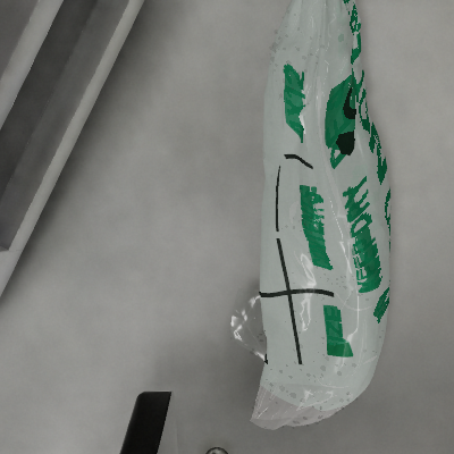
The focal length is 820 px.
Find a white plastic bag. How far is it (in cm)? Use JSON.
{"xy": [311, 310], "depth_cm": 20.8}
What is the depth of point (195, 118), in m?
0.23
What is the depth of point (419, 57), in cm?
22.5
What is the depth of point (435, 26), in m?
0.23
